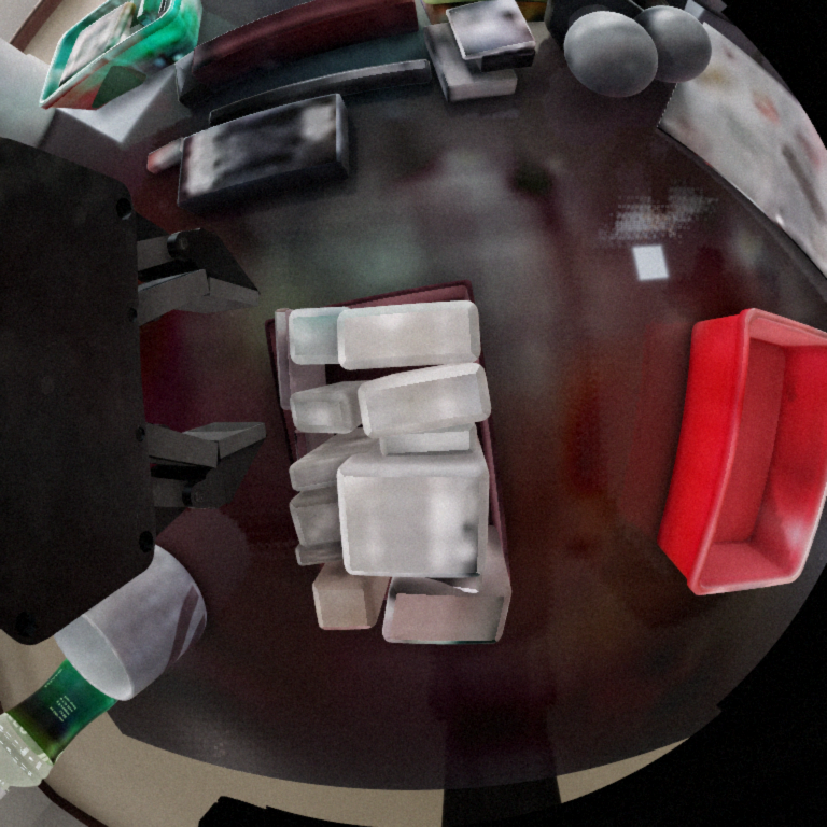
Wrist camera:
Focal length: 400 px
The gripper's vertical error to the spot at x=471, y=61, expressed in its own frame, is 177 mm up.
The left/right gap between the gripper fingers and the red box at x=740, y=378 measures 225 mm to the right.
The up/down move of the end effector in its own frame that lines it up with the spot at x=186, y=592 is 154 mm down.
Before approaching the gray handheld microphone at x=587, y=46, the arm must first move 163 mm to the right and 170 mm up.
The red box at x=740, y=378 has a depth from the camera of 142 mm.
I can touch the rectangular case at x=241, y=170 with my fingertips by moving 25 mm to the left, 111 mm up and 40 mm forward.
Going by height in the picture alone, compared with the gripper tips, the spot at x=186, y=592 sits lower.
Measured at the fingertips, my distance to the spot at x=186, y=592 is 183 mm.
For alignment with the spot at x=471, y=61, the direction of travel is right.
